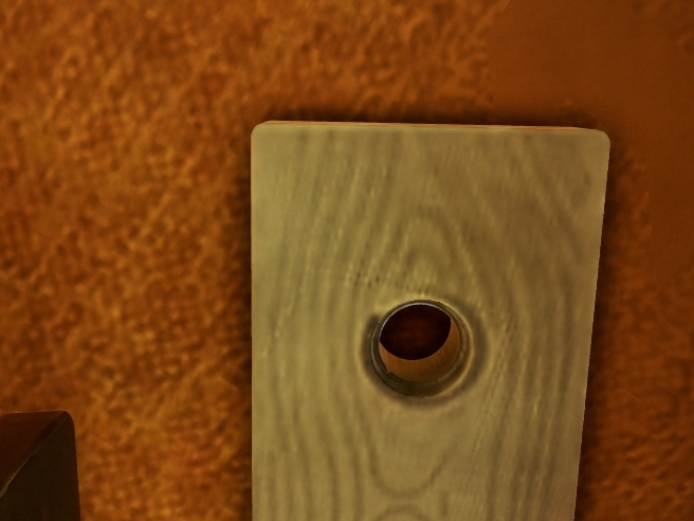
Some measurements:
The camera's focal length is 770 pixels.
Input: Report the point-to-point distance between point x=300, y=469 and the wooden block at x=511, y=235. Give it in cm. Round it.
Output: 4
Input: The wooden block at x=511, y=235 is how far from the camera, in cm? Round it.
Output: 9
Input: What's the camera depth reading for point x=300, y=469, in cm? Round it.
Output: 9
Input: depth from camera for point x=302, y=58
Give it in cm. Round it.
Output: 9
